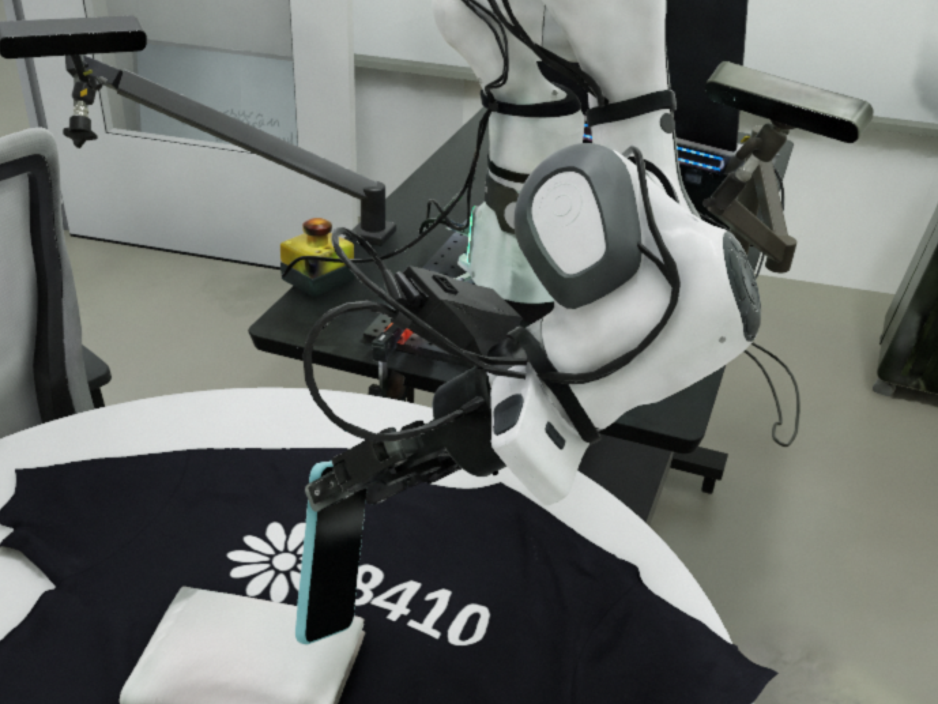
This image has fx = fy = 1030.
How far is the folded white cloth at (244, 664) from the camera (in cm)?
87.6
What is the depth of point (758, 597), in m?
2.039
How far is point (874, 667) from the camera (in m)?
1.905
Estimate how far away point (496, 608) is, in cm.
95.7
